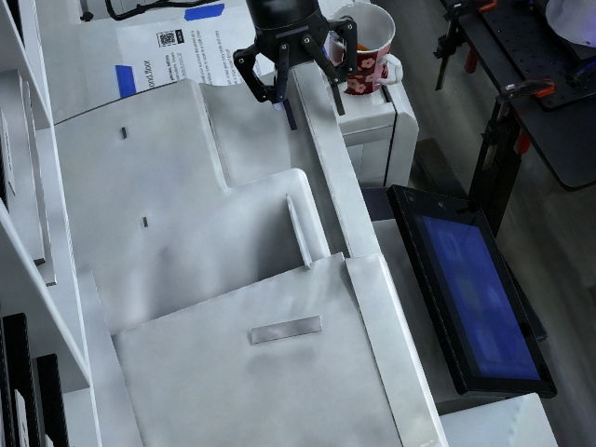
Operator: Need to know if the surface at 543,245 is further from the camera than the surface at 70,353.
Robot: yes
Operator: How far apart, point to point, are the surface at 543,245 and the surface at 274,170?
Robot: 142.1 cm
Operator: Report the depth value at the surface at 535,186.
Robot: 242.8 cm
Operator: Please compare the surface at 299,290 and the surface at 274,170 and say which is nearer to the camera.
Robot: the surface at 299,290
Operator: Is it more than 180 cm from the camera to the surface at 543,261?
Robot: yes
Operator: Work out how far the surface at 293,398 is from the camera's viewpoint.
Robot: 83.1 cm
